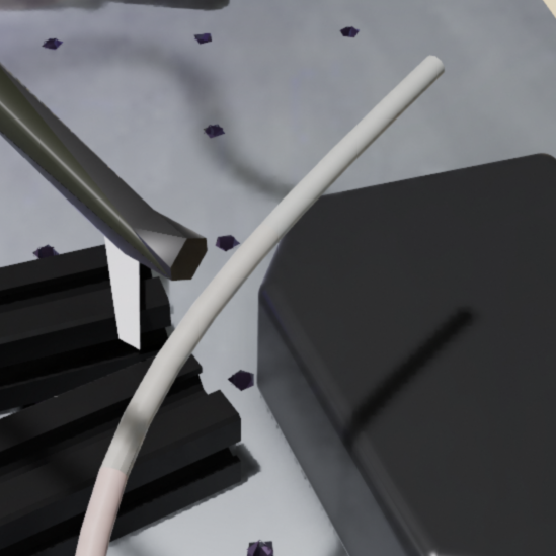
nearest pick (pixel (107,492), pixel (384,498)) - Pixel (107,492)
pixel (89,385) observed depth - 22.5 centimeters
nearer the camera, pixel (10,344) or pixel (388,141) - Pixel (10,344)
